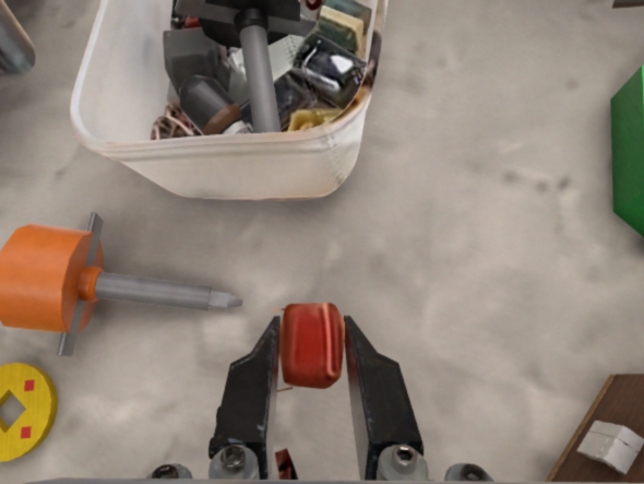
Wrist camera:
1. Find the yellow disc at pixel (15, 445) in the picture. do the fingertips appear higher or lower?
Higher.
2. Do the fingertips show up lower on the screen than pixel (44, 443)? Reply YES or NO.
NO.
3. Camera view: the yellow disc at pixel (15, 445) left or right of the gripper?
left
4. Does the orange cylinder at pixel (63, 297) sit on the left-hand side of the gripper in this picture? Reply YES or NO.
YES.
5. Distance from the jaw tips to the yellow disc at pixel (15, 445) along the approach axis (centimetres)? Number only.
0.7
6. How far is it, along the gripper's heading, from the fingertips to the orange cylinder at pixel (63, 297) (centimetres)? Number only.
2.0
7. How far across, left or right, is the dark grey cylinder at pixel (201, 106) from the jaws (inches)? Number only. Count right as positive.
-1.8
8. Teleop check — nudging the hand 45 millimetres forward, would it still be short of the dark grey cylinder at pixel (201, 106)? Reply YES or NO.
YES.
